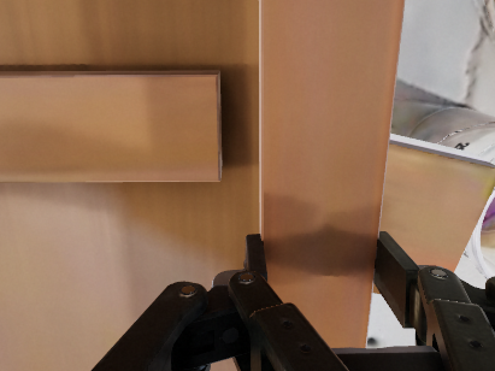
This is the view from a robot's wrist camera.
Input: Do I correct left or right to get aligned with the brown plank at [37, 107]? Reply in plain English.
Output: Relative to the gripper, the brown plank at [37, 107] is on the left.
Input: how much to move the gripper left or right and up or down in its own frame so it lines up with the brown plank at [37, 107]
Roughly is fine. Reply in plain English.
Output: The sideways and vertical offset from the gripper's axis to the brown plank at [37, 107] is 0.13 m to the left and 0.06 m up.
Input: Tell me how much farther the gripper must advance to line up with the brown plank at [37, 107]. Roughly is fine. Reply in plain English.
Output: Ignoring sideways offset, the brown plank at [37, 107] is ahead of the fingertips along the gripper's pointing direction by 0.01 m.
